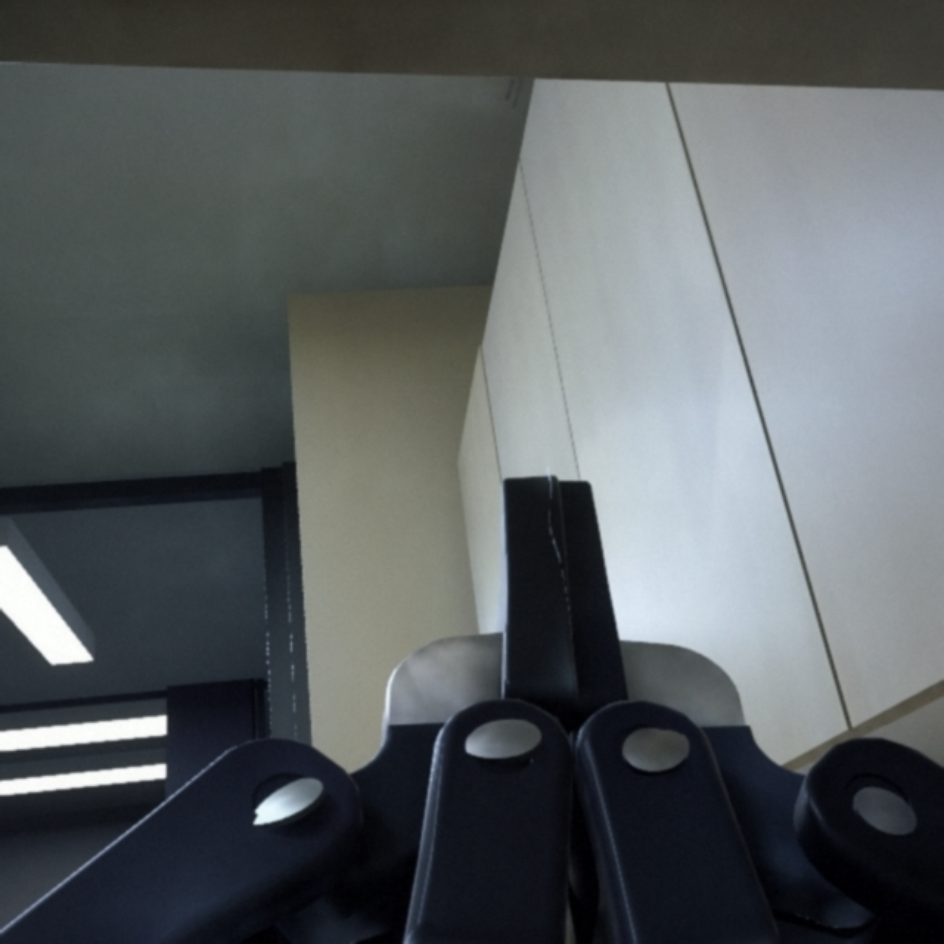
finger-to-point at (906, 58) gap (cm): 7.1
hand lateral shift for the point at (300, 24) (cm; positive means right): -2.6
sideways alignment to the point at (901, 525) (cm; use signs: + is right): 18.3
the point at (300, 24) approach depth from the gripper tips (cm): 0.8
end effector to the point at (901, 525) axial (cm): 25.2
